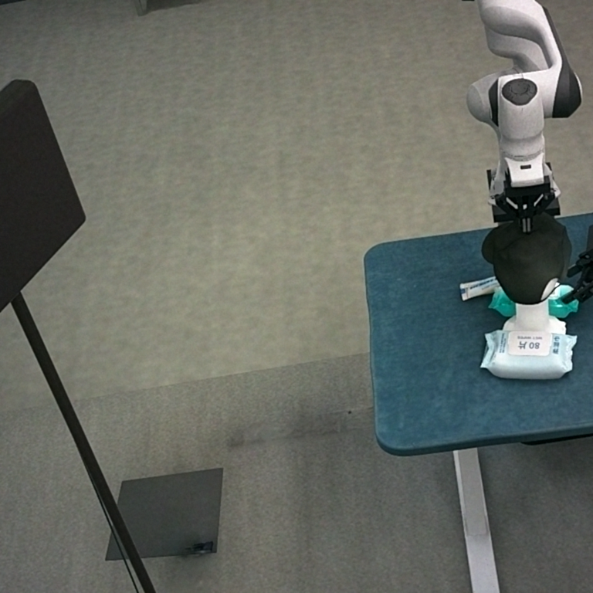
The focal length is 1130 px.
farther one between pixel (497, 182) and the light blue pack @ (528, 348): pixel (497, 182)
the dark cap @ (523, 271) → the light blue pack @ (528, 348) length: 0.6 ft
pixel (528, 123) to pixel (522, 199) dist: 0.7 ft
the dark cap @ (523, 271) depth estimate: 7.9 ft
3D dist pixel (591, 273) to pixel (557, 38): 1.8 ft
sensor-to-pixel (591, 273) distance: 8.3 ft
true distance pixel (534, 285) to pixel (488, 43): 2.1 ft
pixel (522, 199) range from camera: 7.7 ft
